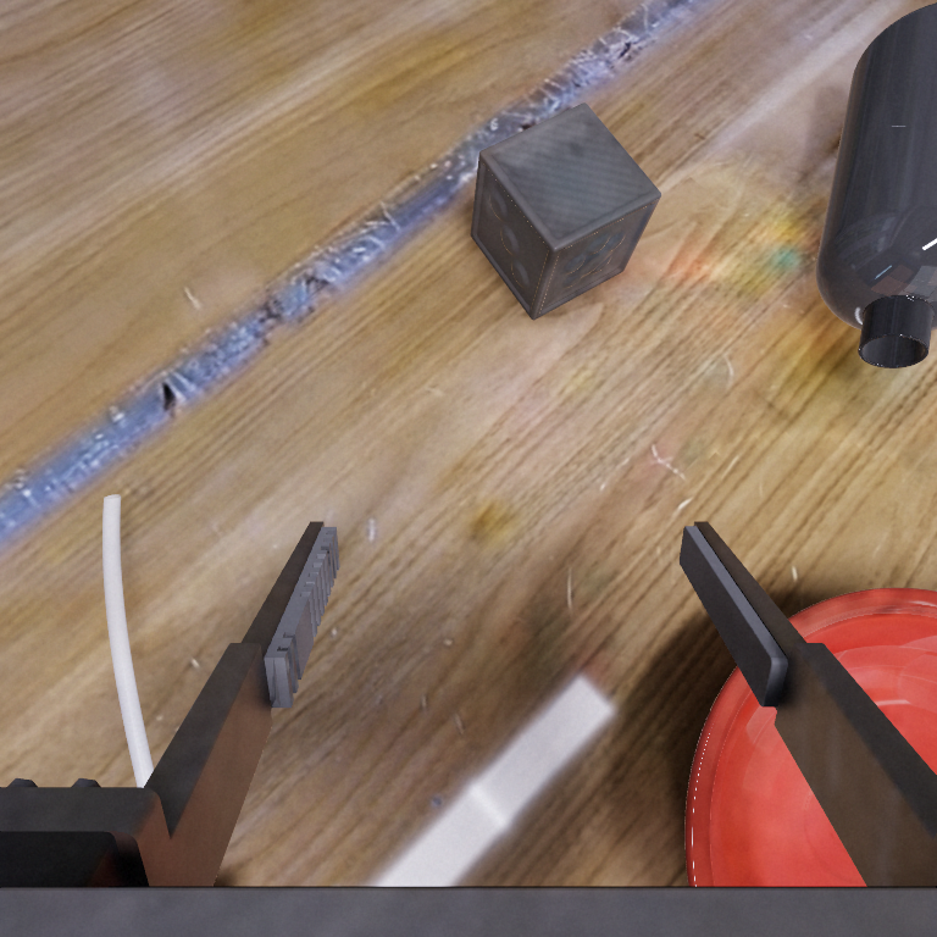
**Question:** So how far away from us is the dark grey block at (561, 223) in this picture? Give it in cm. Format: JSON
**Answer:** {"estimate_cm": 26}

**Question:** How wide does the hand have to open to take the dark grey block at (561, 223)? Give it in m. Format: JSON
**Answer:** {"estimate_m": 0.08}

